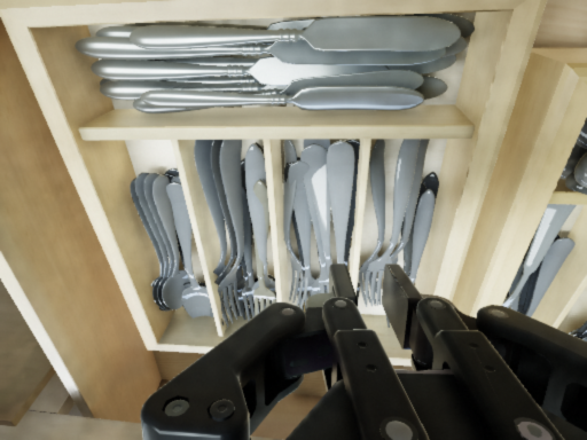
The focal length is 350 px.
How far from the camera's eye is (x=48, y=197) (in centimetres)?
27.7

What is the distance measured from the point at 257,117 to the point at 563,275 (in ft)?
0.965

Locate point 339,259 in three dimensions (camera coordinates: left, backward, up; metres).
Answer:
(-0.041, -0.312, -0.035)

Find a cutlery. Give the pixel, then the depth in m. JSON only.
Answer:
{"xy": [296, 65], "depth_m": 0.233}

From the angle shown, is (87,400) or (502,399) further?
(87,400)

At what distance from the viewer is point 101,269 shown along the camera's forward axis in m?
0.353

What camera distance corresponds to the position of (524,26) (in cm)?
17.9

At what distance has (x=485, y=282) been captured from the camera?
27.7cm

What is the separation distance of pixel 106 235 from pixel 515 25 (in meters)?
0.308

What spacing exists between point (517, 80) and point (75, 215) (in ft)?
1.130

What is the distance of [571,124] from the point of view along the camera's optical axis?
0.654 ft

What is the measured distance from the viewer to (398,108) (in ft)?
0.785

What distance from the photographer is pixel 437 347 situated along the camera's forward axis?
0.332 feet

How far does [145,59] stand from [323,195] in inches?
6.36

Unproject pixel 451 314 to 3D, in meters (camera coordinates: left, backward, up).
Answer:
(-0.052, -0.115, -0.031)

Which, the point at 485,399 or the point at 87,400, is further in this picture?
the point at 87,400

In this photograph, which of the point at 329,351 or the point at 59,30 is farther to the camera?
the point at 59,30

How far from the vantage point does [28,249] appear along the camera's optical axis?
0.855 feet

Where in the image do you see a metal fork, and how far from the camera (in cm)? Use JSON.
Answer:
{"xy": [289, 206], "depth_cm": 29.9}
